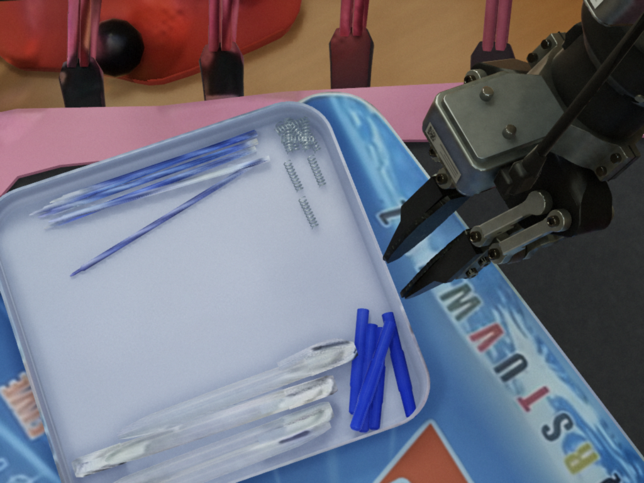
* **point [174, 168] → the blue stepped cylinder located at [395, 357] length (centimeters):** 16
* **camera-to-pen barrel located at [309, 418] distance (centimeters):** 102
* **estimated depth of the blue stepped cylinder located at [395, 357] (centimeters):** 104
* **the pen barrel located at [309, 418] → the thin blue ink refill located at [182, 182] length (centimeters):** 15
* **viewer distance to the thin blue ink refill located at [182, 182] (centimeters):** 107
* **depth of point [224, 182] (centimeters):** 107
